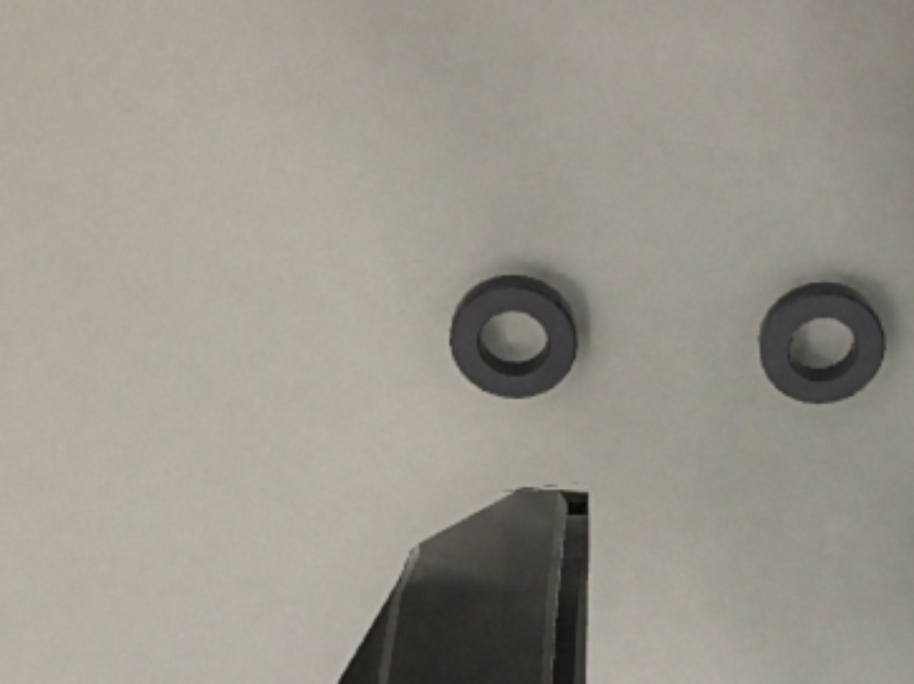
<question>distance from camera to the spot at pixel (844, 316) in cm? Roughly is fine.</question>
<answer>13 centimeters.</answer>
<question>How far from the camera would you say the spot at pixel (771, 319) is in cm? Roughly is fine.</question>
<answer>13 centimeters.</answer>
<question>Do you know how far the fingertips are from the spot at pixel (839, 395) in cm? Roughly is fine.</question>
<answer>2 centimeters.</answer>
